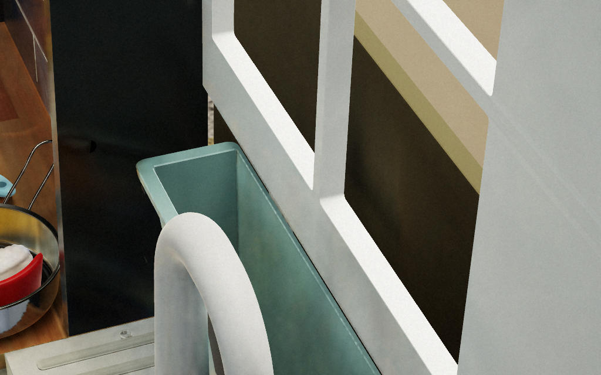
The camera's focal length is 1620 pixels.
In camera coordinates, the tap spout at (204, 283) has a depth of sixty-one centimetres.
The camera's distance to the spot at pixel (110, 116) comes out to eighty-two centimetres.
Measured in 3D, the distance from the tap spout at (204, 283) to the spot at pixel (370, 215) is thirty-three centimetres.
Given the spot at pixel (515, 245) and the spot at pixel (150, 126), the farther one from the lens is the spot at pixel (150, 126).
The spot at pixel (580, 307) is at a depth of forty-nine centimetres.
